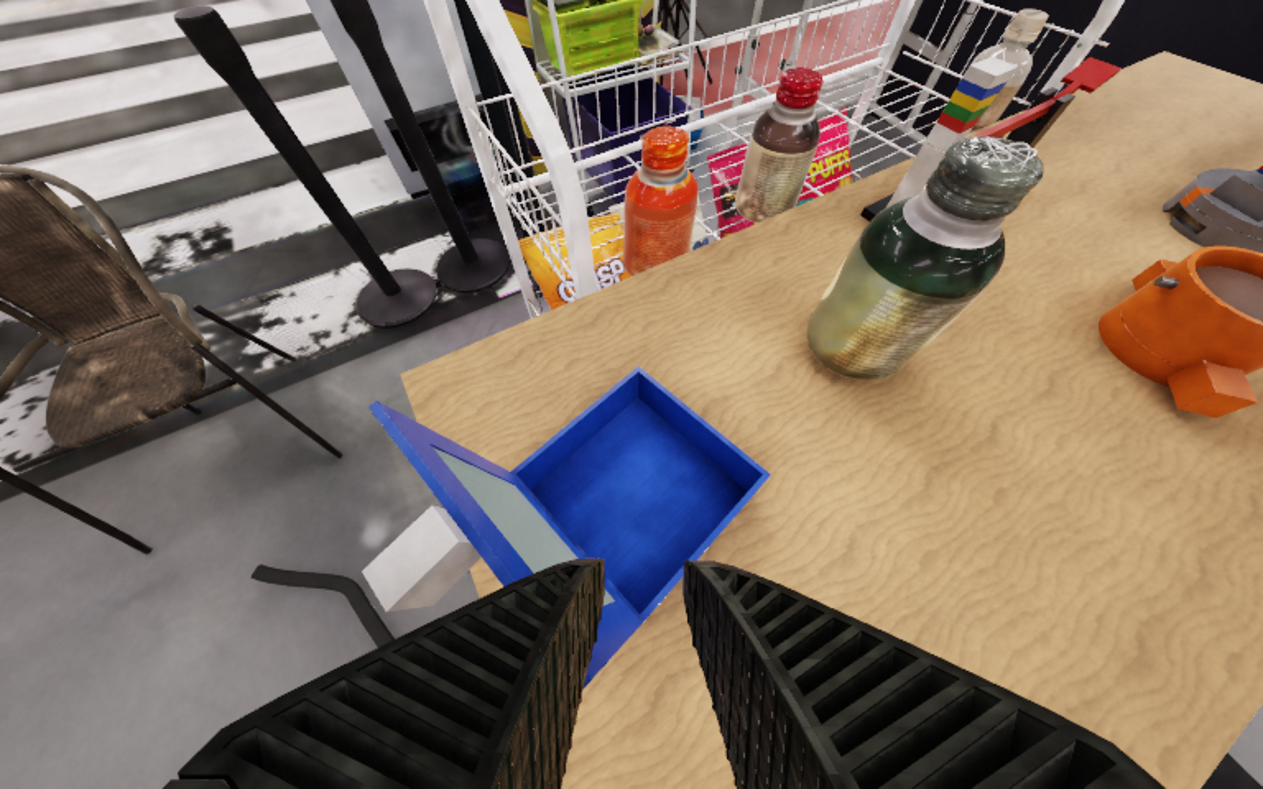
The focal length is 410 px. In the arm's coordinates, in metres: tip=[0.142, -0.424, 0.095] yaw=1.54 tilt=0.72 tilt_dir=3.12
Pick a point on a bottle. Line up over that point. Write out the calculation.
Bottle: pixel (936, 270)
Spot straight below the gripper: (639, 613)
Gap right in the picture ≈ 0.142 m
Gap up in the picture ≈ 0.140 m
Picture right, in the arm's axes = (cos(yaw), sin(yaw)) = (cos(1.54), sin(1.54)) = (0.031, 1.000)
Picture up, in the arm's axes = (-sin(yaw), cos(yaw)) = (-1.000, 0.031)
Move = gap right × picture right + gap up × picture up = 0.142 × (0.031, 1.000) + 0.140 × (-1.000, 0.031) = (-0.136, 0.146) m
Target = tip + move = (0.142, -0.424) + (-0.136, 0.146) = (0.006, -0.278) m
Length of the move = √((-0.136)² + 0.146²) = 0.200 m
Lined up before the move (within 0.02 m)? 0.200 ≥ 0.02, so no
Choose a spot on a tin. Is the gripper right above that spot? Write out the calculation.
Tin: pixel (635, 462)
Spot straight below the gripper: (639, 613)
Gap right in the picture ≈ -0.001 m
Gap up in the picture ≈ 0.078 m
Picture right, in the arm's axes = (cos(yaw), sin(yaw)) = (cos(1.54), sin(1.54)) = (0.031, 1.000)
Picture up, in the arm's axes = (-sin(yaw), cos(yaw)) = (-1.000, 0.031)
Move = gap right × picture right + gap up × picture up = -0.001 × (0.031, 1.000) + 0.078 × (-1.000, 0.031) = (-0.078, 0.001) m
Target = tip + move = (0.142, -0.424) + (-0.078, 0.001) = (0.064, -0.423) m
Length of the move = √((-0.078)² + 0.001²) = 0.078 m
Lined up (within 0.02 m)? 0.078 ≥ 0.02, so no
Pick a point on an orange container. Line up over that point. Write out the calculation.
Orange container: pixel (1214, 364)
Spot straight below the gripper: (639, 613)
Gap right in the picture ≈ 0.349 m
Gap up in the picture ≈ 0.133 m
Picture right, in the arm's axes = (cos(yaw), sin(yaw)) = (cos(1.54), sin(1.54)) = (0.031, 1.000)
Picture up, in the arm's axes = (-sin(yaw), cos(yaw)) = (-1.000, 0.031)
Move = gap right × picture right + gap up × picture up = 0.349 × (0.031, 1.000) + 0.133 × (-1.000, 0.031) = (-0.122, 0.353) m
Target = tip + move = (0.142, -0.424) + (-0.122, 0.353) = (0.020, -0.071) m
Length of the move = √((-0.122)² + 0.353²) = 0.373 m
Lined up before the move (within 0.02 m)? 0.373 ≥ 0.02, so no
